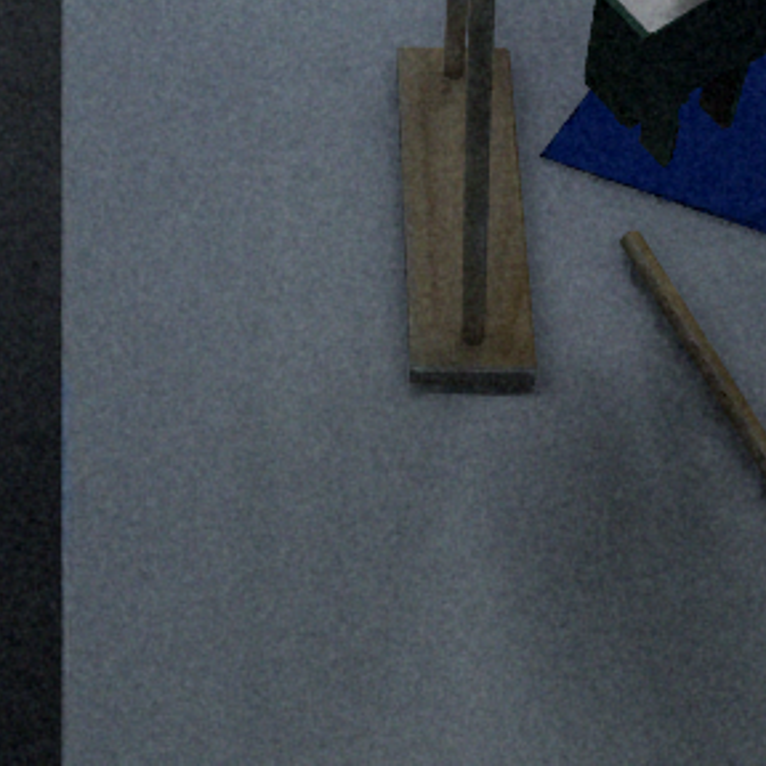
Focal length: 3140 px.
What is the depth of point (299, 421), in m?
1.963
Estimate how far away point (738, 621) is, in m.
1.849
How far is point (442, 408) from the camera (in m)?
1.976
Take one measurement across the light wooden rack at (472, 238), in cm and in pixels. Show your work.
Actual span: about 8.0 cm
Edges: (401, 155), (518, 148)
Span in pixels = sqrt((518 - 401)^2 + (155 - 148)^2) = 117 px
